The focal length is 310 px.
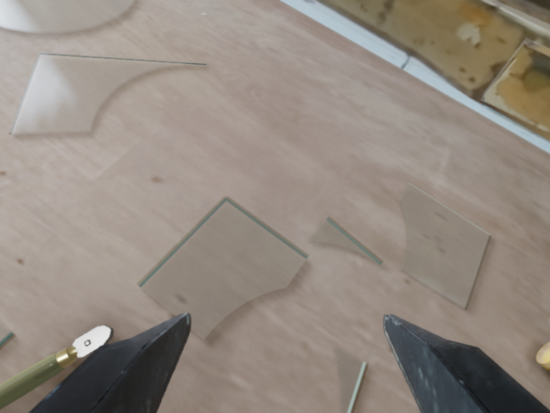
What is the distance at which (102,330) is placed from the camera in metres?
0.24

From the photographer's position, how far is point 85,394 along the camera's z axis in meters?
0.06

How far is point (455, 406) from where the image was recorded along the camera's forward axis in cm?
6.4

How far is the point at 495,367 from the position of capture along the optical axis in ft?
0.22

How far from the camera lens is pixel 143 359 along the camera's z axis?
0.07 meters

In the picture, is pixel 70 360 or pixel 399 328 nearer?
pixel 399 328

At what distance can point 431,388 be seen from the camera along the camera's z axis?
0.07 meters

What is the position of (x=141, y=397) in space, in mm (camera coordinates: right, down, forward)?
(-32, 45, 74)

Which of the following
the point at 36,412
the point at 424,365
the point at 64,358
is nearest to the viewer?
the point at 36,412

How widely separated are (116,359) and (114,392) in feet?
0.04

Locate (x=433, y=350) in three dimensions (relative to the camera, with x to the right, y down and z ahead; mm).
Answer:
(39, 35, 74)

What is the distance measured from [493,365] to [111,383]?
83 millimetres

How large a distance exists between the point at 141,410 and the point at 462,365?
7.6 cm

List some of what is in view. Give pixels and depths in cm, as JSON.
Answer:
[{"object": "small clear glass triangle", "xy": [334, 233], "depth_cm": 31.7}, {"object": "green glass cutter", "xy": [23, 386], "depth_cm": 21.4}, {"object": "clear glass offcut", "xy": [69, 89], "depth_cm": 35.5}]

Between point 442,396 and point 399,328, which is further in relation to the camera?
point 399,328

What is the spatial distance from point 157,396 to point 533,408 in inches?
3.34

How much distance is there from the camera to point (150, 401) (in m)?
0.08

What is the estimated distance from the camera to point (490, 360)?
2.76 inches
